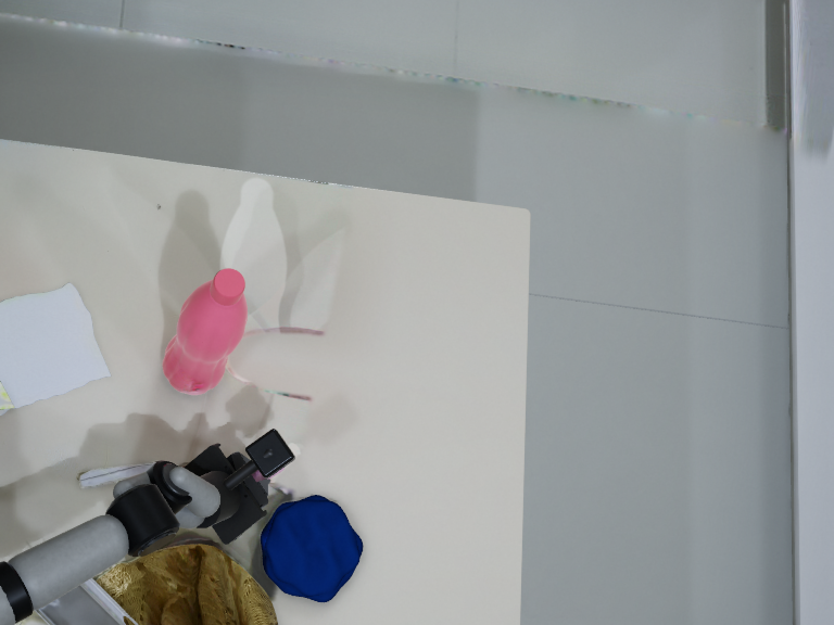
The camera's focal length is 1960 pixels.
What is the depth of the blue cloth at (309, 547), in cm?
235.2
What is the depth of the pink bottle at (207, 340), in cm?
224.9
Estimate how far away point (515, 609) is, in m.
2.406
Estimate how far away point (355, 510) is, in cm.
240.0
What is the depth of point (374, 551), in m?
2.387
